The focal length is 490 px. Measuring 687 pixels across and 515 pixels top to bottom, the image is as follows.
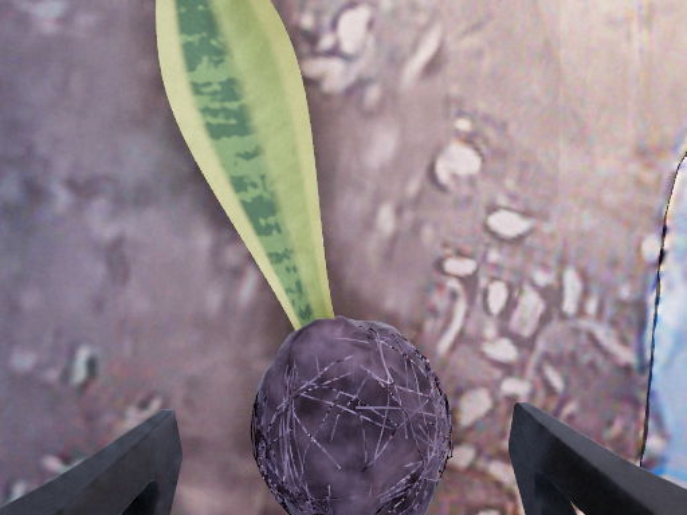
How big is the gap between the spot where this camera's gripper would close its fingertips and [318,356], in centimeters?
1.7

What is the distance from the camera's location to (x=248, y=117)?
0.14 metres

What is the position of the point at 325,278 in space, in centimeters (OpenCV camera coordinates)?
(-0.4, 0.5, 12.0)

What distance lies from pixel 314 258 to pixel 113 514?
0.07 meters

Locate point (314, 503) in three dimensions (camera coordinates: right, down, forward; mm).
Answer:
(-6, 53, 105)

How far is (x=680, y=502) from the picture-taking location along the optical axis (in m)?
0.07

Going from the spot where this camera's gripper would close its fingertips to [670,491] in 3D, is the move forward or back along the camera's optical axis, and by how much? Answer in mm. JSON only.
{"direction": "back", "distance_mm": 43}

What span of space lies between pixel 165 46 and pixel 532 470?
13.7 cm

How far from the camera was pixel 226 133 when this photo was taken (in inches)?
5.25

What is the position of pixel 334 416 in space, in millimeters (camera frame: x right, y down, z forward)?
(-2, 34, 105)

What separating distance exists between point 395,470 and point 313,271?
0.05 m

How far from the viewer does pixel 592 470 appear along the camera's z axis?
0.254ft

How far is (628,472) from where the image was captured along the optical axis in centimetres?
7.5

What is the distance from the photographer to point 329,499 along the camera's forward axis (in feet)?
0.33

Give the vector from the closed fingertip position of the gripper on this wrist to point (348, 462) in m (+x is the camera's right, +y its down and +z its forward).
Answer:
(0.001, 0.004, -0.011)

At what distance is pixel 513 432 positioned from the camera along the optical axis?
0.11 m

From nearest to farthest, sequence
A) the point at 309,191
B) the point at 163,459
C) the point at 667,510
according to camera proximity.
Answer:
the point at 667,510 → the point at 163,459 → the point at 309,191

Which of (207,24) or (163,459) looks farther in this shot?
(207,24)

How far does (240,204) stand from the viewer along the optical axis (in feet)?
0.42

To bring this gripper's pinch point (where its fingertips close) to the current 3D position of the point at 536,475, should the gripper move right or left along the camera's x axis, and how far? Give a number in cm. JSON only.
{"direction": "right", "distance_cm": 3.8}

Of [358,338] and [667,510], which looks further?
[358,338]

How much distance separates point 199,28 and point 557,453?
13.7 cm

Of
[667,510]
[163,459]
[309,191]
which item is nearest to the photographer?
[667,510]

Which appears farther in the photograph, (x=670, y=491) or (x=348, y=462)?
(x=348, y=462)

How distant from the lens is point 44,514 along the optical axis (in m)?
0.07
